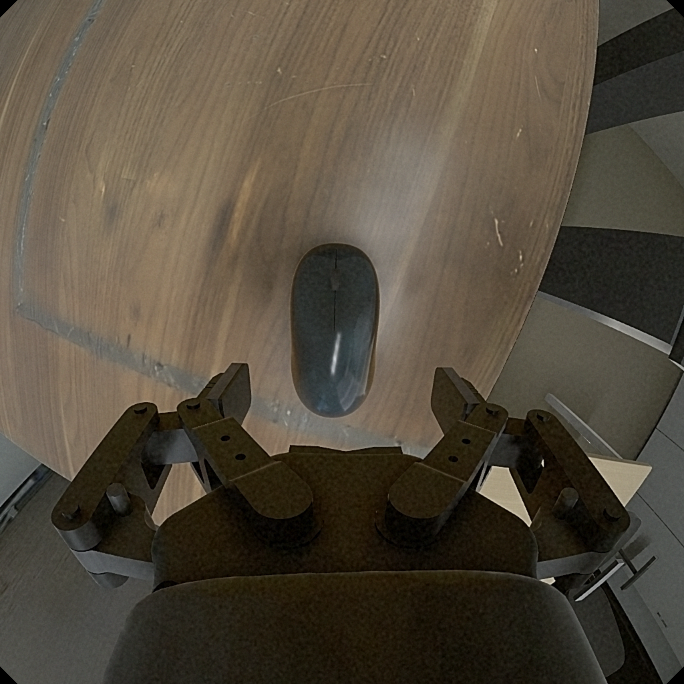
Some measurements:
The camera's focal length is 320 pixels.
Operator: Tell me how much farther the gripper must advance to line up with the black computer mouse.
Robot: The forward distance from the fingertips along the gripper's axis to the black computer mouse is 1.8 inches.
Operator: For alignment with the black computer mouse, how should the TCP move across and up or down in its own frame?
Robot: Centering the claw on the black computer mouse means moving it 0.3 inches left and 0.7 inches up.
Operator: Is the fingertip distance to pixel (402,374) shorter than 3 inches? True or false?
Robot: False
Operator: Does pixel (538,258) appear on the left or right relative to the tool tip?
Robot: In the photo, pixel (538,258) is found to the right of the gripper.
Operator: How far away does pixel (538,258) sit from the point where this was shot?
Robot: The distance between the lens and pixel (538,258) is 8.4 inches.
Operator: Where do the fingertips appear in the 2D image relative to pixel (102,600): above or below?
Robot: The fingertips appear above pixel (102,600) in the 2D image.
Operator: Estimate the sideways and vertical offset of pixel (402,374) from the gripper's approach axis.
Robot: In the tool frame, pointing the fingers straight at pixel (402,374) calls for a shift of 1.8 inches right and 1.4 inches down.
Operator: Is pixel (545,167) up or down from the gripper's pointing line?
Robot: In the gripper's frame, pointing straight at pixel (545,167) requires the gripper to move up.
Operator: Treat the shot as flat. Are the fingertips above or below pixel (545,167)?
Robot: In the shot, the fingertips are below pixel (545,167).
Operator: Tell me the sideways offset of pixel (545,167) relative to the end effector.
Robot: The lateral shift required before the jaws line up with pixel (545,167) is 6.2 inches right.
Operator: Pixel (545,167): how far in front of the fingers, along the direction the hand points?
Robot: Along the gripper's pointing direction, pixel (545,167) lies ahead of the fingertips by 3.3 inches.
